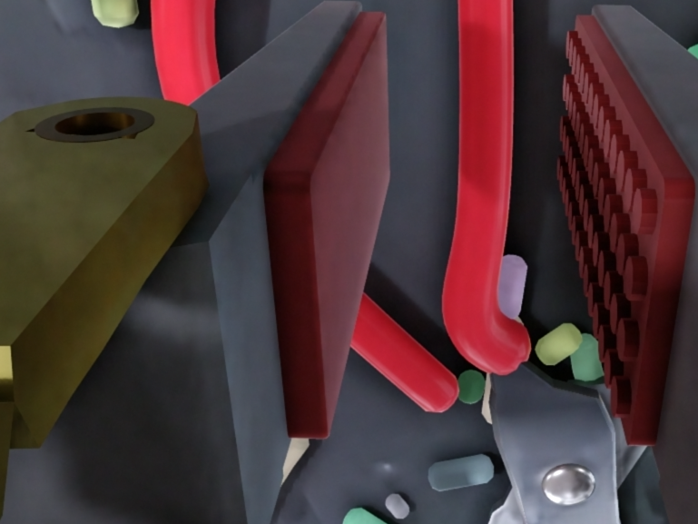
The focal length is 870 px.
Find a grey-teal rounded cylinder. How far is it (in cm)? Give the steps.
Location: (457, 477)
Opposite edges: (428, 478), (493, 466)
Span in pixels = √((493 − 428)² + (478 − 466)²) = 66 px
Physical span ≈ 1.4 cm
Depth = focal length × physical span ÷ span in pixels = 870 × 1.4 ÷ 66 = 18.5 cm
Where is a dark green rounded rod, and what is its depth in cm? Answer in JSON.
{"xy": [472, 385], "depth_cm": 17.3}
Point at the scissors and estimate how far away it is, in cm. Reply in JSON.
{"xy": [546, 439], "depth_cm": 17.3}
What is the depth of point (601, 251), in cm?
7.4
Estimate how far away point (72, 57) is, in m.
0.148
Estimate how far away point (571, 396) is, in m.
0.168
